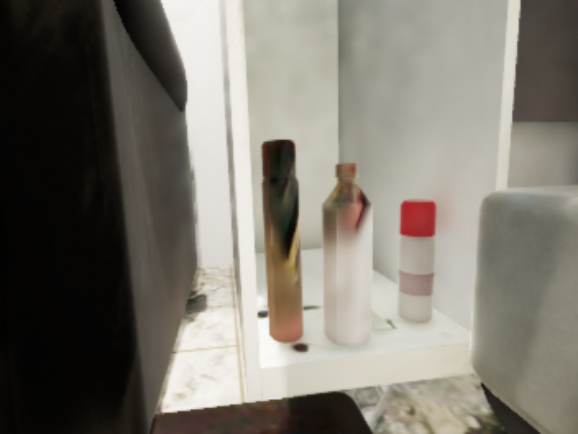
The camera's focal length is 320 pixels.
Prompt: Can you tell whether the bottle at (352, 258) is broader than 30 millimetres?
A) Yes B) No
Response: A

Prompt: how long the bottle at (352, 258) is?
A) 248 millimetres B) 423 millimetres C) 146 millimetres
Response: A

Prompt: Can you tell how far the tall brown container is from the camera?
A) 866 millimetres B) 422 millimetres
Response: B

